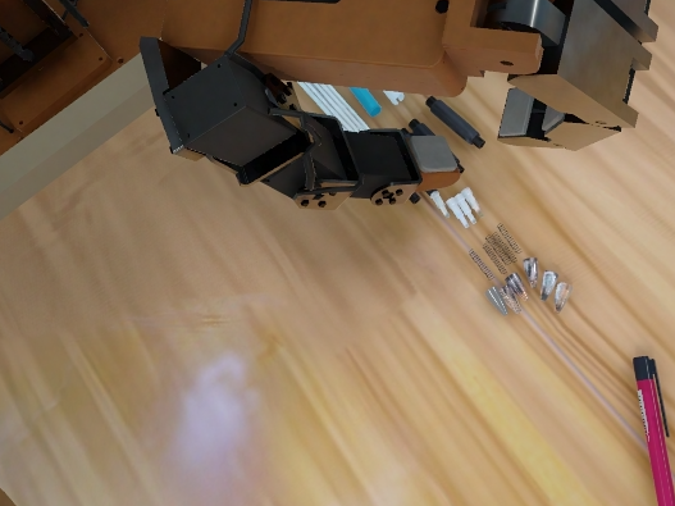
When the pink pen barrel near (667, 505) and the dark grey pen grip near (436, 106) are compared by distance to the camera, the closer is the pink pen barrel.
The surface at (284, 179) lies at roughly 29.6 cm from the camera.
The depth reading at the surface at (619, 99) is 24.9 cm.
